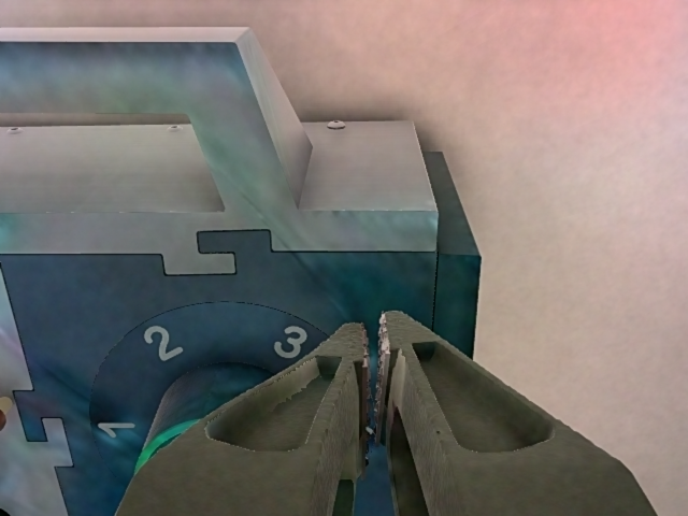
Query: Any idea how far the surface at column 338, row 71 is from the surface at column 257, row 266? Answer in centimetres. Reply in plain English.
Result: ~8.7 cm
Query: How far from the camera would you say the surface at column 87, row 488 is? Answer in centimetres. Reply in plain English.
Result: That's 18.3 cm.
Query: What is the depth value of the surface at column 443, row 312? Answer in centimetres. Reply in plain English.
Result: Estimated at 15.5 cm.
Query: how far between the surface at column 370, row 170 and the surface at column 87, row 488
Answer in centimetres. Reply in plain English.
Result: They're about 11.7 cm apart.
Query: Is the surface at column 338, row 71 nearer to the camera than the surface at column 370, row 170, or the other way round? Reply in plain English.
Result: Closer: the surface at column 370, row 170
